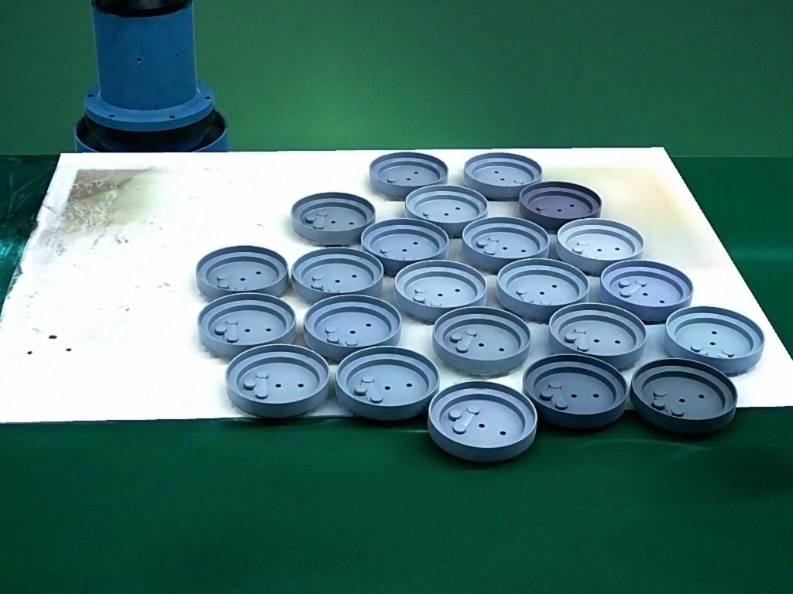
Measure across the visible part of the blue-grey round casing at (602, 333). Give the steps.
Real size ≈ 6.5 cm
Edges: (549, 321), (645, 344)
Size in the image = sqrt((645 - 549)^2 + (344 - 321)^2) = 99 px
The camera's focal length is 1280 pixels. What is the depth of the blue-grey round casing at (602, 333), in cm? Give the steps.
Depth = focal length * real size / size in the image = 1280 * 6.5 / 99 = 84.0 cm
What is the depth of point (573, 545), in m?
0.681
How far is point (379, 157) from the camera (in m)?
1.050
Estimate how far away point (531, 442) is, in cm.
74.8
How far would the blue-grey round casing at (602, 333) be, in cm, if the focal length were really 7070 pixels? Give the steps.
Depth = focal length * real size / size in the image = 7070 * 6.5 / 99 = 464.2 cm
